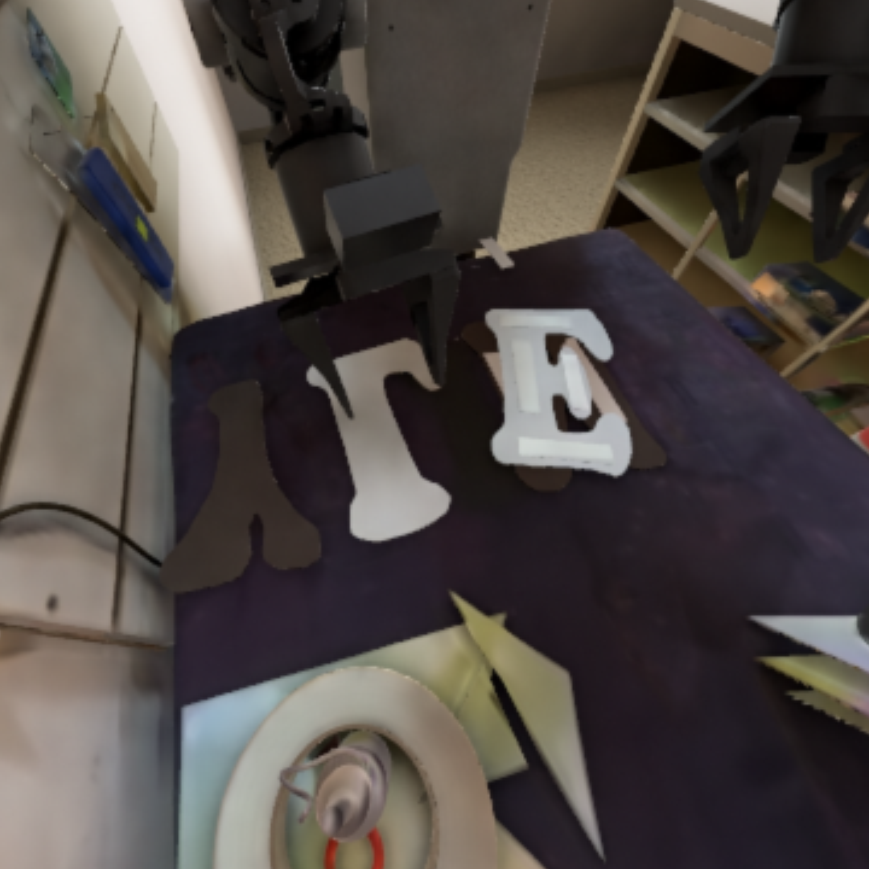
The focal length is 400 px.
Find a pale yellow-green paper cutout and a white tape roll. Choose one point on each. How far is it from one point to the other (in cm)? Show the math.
Pale yellow-green paper cutout: pixel (529, 674), depth ~ 25.0 cm
White tape roll: pixel (261, 792), depth ~ 21.3 cm
Gap in the image plane ~ 15.9 cm
Depth gap = 25.0 - 21.3 = 3.7 cm
Straight-line distance = sqrt(gap in the image plane**2 + depth gap**2) = sqrt(15.9**2 + 3.7**2) = 16.3 cm
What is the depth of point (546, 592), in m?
0.278
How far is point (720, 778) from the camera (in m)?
0.223
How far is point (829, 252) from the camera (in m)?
0.280
